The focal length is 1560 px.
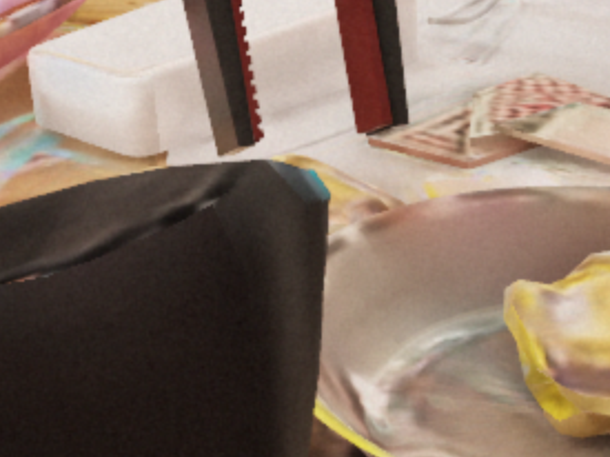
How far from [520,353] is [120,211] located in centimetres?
15.8

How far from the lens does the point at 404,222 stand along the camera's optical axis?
394mm

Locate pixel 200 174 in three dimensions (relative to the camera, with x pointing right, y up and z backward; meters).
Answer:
(-0.016, 0.008, -0.237)

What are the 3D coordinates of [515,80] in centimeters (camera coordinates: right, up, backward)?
(7.2, 5.1, -54.1)

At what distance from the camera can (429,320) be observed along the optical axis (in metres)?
0.381

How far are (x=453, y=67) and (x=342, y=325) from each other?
227 mm

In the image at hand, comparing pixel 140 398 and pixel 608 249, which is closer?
pixel 140 398

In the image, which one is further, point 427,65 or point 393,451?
point 427,65

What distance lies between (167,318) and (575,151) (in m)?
0.287

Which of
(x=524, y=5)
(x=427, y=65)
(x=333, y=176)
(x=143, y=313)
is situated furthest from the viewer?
(x=524, y=5)

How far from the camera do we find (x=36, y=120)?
0.521 m

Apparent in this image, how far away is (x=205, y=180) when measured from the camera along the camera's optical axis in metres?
0.230

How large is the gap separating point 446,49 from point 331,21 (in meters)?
0.068

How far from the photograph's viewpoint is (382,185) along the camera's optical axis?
46.7 cm

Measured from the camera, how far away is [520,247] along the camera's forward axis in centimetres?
39.9

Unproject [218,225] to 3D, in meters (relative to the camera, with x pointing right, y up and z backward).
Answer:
(-0.012, 0.000, -0.212)

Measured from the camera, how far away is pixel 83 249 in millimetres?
215

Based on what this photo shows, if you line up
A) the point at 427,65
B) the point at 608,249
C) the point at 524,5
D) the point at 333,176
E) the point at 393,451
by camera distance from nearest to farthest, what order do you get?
the point at 393,451, the point at 608,249, the point at 333,176, the point at 427,65, the point at 524,5

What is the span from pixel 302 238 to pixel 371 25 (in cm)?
18.0

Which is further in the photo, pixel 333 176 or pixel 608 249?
pixel 333 176

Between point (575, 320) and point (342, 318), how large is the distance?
0.173 ft

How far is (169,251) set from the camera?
209 millimetres

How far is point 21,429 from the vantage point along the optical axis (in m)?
0.212
